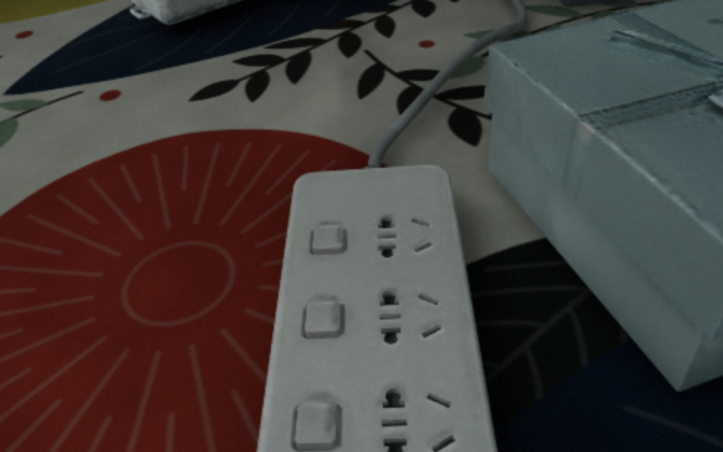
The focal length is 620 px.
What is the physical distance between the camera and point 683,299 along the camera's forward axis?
0.201 meters

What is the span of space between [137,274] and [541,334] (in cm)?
18.4

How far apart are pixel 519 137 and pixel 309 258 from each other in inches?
4.29

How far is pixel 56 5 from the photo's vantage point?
56.0 cm

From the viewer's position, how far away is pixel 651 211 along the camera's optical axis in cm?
20.5

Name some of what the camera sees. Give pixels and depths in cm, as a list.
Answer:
- power strip cable (436, 81): 36.6 cm
- gift box lid (709, 89): 23.7 cm

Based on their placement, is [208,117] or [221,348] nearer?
[221,348]

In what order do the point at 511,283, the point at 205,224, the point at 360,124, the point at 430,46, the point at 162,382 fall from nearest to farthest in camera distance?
the point at 162,382
the point at 511,283
the point at 205,224
the point at 360,124
the point at 430,46

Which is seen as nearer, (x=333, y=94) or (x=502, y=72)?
(x=502, y=72)

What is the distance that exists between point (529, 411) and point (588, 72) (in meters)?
0.137

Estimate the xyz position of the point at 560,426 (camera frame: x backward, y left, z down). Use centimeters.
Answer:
(-22.0, -6.9, 7.0)

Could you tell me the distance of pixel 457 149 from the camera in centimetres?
34.5

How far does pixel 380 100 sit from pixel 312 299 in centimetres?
19.2

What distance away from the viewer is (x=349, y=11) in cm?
49.4

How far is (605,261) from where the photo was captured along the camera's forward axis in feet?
0.800

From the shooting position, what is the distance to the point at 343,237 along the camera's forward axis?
0.255m

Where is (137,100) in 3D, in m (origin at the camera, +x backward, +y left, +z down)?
(-0.417, 0.153, -0.086)

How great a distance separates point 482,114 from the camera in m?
0.370
